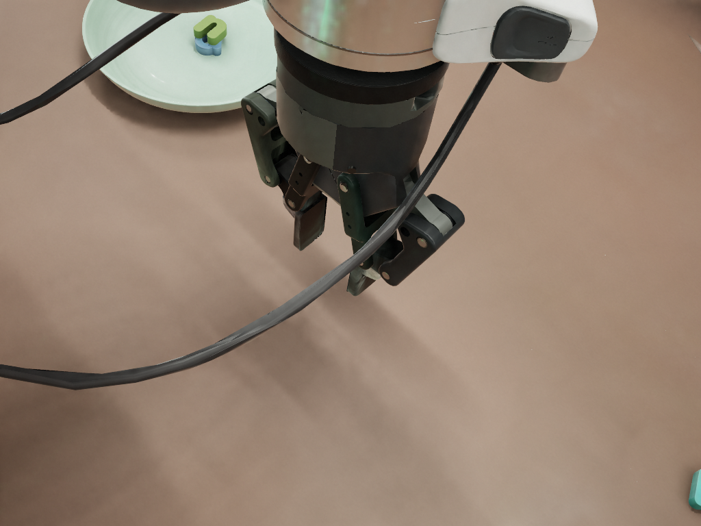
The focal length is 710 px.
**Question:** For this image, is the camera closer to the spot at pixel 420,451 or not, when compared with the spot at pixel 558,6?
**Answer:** No

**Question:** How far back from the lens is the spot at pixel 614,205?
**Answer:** Roughly 590 millimeters

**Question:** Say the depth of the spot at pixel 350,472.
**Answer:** Roughly 450 millimeters

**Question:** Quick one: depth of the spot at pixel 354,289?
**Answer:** Roughly 426 millimeters

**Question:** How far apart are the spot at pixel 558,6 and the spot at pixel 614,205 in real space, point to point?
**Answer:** Roughly 361 millimeters

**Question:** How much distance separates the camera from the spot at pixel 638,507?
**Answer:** Roughly 457 millimeters

